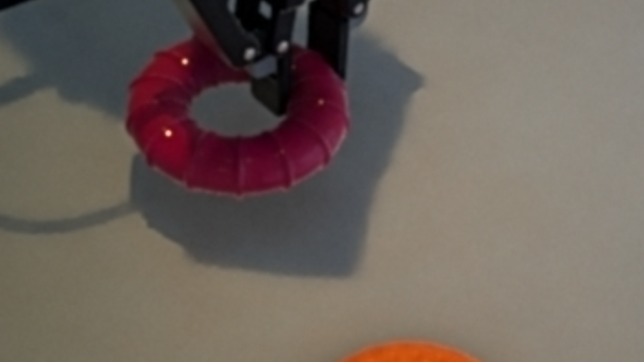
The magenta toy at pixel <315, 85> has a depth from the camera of 57 centimeters.
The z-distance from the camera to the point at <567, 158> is 62 centimeters.
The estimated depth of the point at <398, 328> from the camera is 55 centimeters.
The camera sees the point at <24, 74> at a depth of 64 centimeters.
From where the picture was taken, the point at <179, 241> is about 57 centimeters away.
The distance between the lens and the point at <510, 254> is 58 centimeters.
